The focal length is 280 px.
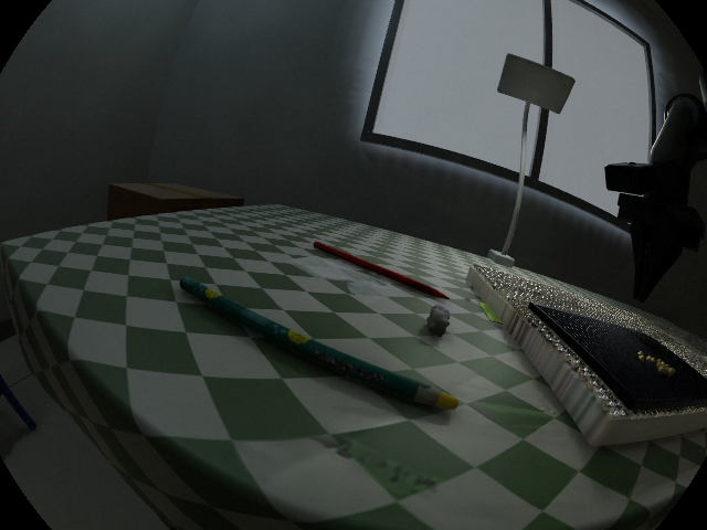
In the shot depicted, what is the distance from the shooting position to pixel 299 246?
327 mm

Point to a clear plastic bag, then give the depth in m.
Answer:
[312,266], 0.247 m

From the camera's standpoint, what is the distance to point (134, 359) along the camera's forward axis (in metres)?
0.086

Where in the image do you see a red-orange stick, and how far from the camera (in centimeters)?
[423,289], 25.6 centimeters

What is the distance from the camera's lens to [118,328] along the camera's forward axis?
0.098 m

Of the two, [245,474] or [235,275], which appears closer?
[245,474]

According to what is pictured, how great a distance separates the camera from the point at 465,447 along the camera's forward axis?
0.085 metres

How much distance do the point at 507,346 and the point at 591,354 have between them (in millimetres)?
70

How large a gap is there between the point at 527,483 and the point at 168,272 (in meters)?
0.239

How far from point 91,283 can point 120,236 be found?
11.8 centimetres

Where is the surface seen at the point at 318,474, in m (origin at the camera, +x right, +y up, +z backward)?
(-0.011, -0.064, -0.067)

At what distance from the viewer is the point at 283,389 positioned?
0.101 meters

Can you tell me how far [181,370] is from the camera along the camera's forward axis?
0.092 m

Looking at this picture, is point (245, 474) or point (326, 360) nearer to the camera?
point (245, 474)

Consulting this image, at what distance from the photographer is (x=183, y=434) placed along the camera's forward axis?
0.065 metres

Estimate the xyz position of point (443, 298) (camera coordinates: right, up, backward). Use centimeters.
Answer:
(8.7, -3.3, -25.7)

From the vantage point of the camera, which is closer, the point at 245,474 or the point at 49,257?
the point at 245,474

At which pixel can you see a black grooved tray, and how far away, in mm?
(608, 359), 111 mm

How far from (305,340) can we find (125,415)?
0.085 metres

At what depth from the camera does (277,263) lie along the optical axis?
25.0 centimetres
